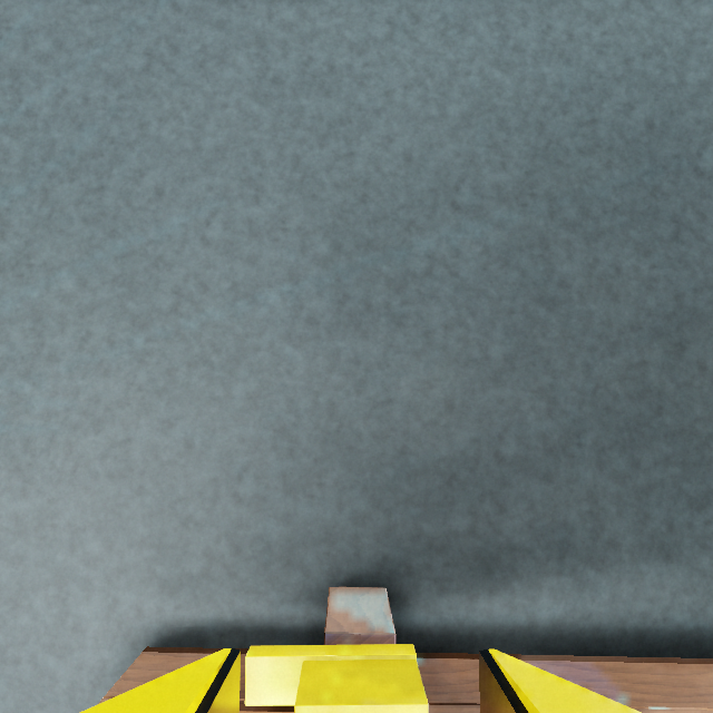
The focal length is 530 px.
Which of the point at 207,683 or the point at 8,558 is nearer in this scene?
the point at 207,683

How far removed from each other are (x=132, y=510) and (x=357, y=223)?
0.11m

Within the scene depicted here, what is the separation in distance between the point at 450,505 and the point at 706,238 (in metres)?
0.11

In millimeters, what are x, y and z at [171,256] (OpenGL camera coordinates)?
(-55, 30, -158)

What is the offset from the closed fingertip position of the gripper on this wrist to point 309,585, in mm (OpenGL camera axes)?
(-13, 4, -43)

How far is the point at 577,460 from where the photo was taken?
153 millimetres

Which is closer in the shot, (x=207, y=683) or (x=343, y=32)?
(x=207, y=683)

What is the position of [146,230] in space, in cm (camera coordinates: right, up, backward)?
(-6.3, 3.8, -15.9)

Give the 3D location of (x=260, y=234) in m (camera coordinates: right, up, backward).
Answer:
(-0.029, 0.037, -0.159)

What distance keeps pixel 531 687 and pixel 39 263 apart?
0.16 meters

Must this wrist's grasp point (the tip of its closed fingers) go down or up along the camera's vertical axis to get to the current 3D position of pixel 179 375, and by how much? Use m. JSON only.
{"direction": "up", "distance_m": 0.063}

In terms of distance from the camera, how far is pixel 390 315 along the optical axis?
6.18 inches

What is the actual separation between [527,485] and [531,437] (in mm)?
14

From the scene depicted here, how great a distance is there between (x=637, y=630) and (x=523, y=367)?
0.263 ft

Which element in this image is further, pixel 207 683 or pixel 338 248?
pixel 338 248

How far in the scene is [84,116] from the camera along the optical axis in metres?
0.16

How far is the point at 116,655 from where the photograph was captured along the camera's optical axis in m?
0.15

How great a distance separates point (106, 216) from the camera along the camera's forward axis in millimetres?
159

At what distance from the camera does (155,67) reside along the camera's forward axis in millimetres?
164

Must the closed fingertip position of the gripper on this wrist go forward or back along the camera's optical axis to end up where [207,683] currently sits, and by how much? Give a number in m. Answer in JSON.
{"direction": "back", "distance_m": 0.021}

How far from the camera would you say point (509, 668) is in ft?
0.30

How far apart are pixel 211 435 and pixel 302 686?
7.3cm

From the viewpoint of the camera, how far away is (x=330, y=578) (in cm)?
14.9

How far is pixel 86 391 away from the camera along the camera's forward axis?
6.04 inches

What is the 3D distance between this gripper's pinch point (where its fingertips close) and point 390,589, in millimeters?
44
